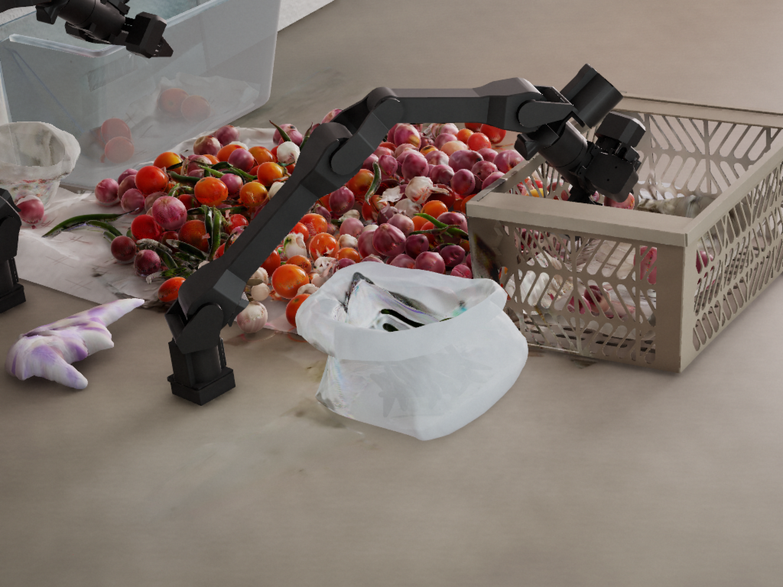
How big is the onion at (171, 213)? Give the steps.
Real size: about 5.1 cm
Opposite edges: (152, 213), (186, 213)
Size in pixels = 186 - 152 = 34 px
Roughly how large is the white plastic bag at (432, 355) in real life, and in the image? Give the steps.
Real size: about 28.3 cm
Opposite edges: (302, 336), (522, 369)
Size in pixels = sqrt((522 - 302)^2 + (369 - 336)^2) = 222 px
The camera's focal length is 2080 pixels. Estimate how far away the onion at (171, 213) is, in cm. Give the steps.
Depth = focal length * real size / size in pixels = 2080 * 5.1 / 34 = 312.0 cm
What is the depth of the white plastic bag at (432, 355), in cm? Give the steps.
Depth = focal length * real size / size in pixels = 2080 * 28.3 / 222 = 265.2 cm
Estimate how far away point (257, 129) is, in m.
3.511
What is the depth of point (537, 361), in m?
2.724
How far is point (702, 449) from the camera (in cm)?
248.6
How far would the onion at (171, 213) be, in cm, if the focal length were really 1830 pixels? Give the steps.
Depth = focal length * real size / size in pixels = 1830 * 5.1 / 34 = 274.5 cm
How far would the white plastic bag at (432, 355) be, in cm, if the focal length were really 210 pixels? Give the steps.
Depth = focal length * real size / size in pixels = 210 * 28.3 / 222 = 26.8 cm
